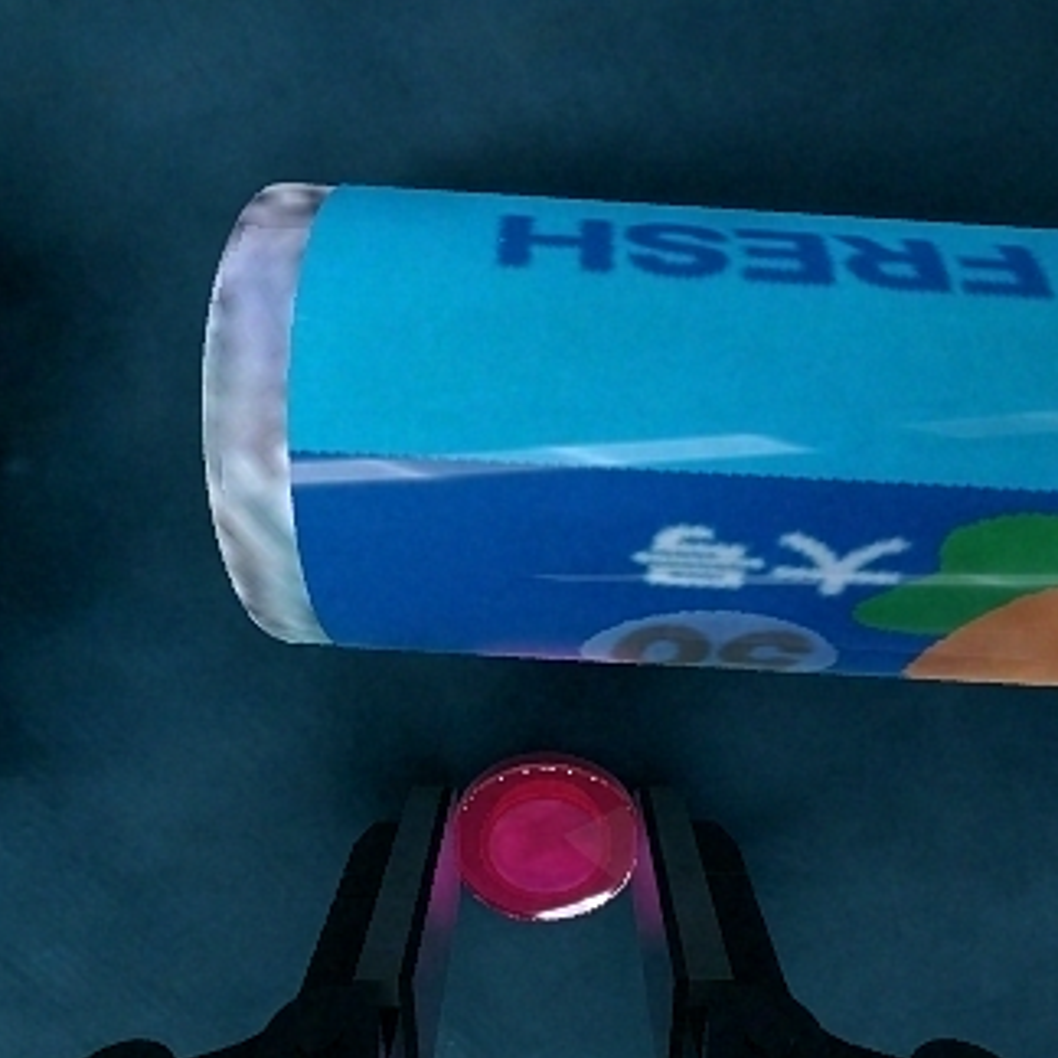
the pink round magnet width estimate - 28 mm
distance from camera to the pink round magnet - 116 mm
